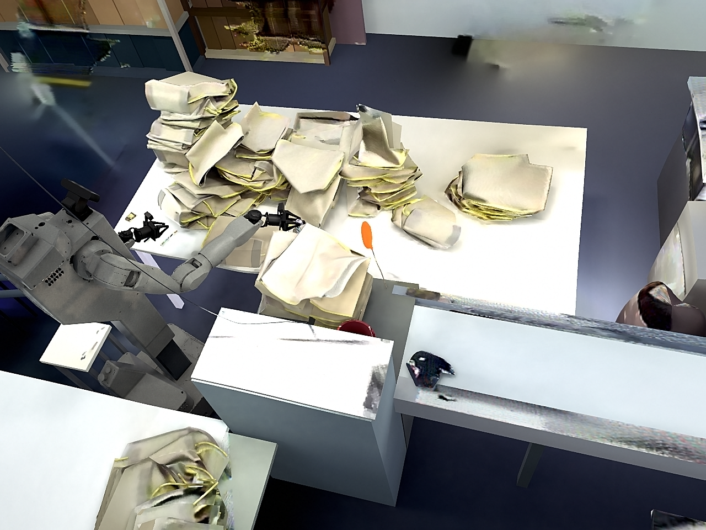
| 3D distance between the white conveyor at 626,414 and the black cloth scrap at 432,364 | 0.73 m |
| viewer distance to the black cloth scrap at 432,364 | 2.34 m |
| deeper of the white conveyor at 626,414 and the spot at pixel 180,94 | The spot at pixel 180,94 |
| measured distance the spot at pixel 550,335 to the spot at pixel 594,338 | 0.17 m |
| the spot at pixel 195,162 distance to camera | 3.09 m |
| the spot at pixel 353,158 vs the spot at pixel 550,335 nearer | The spot at pixel 550,335 |
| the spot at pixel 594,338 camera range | 2.35 m |
